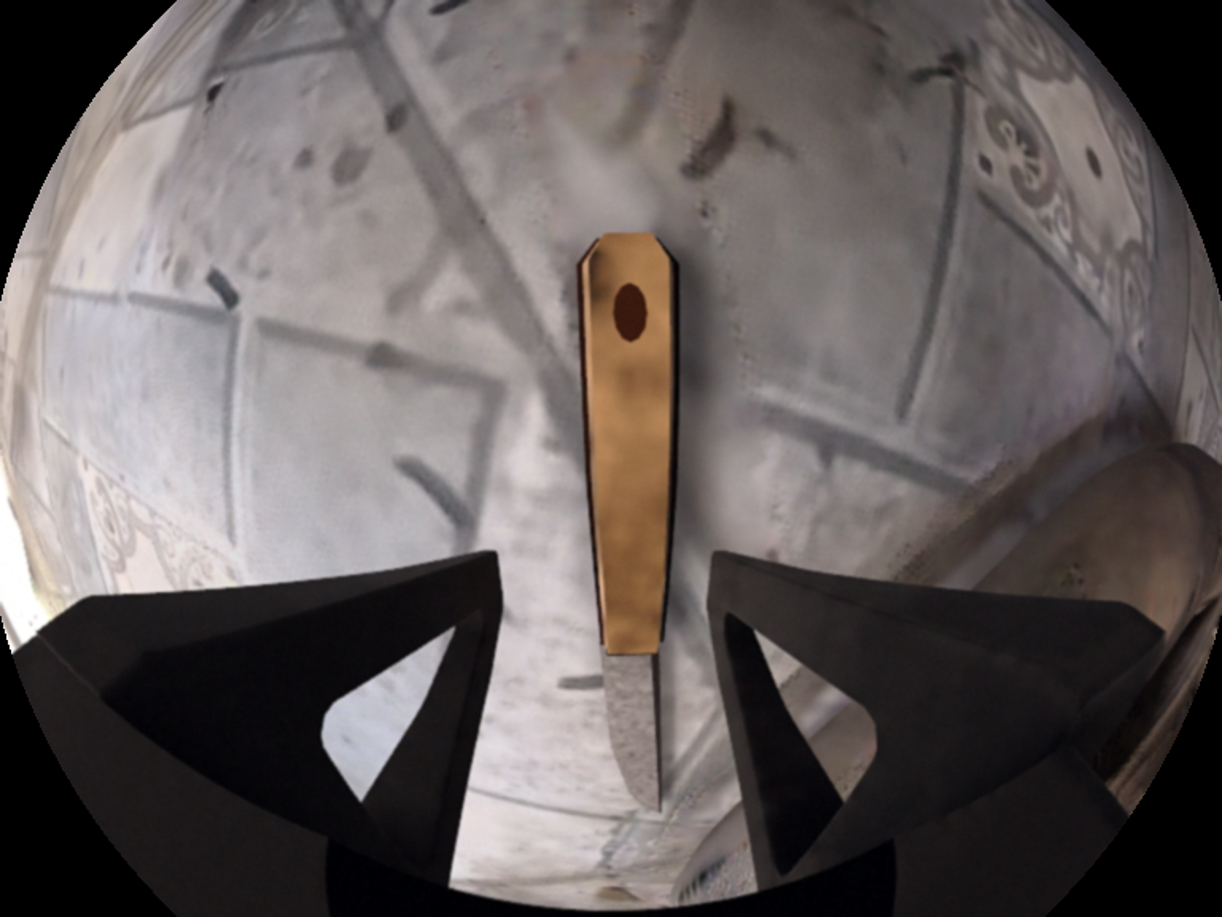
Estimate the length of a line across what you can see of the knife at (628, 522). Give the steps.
Real size ≈ 2.0 cm
Opposite edges: (588, 522), (674, 522)
Size in pixels = 674 - 588 = 86 px
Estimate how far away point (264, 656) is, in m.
0.023
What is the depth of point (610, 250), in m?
0.080
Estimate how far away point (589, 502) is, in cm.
9.9
